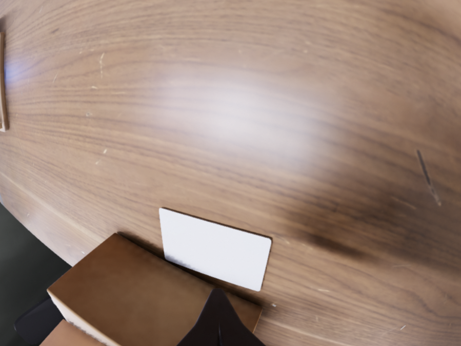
**Question:** Which lies nearer to the arm's fingertips, the surface at (319,300) or the white card at (206,251)? Answer in a sentence.
**Answer:** The white card at (206,251), it's closer.

**Question:** To center the surface at (338,56) on the gripper's axis, what sideways and vertical motion is required? Reply in plain English.
**Answer:** 6.0 cm to the right and 11.1 cm up to line up with the surface at (338,56).

**Question:** please estimate depth for the surface at (338,56)
Answer in a sentence.
**Answer:** The depth is 8.9 cm.

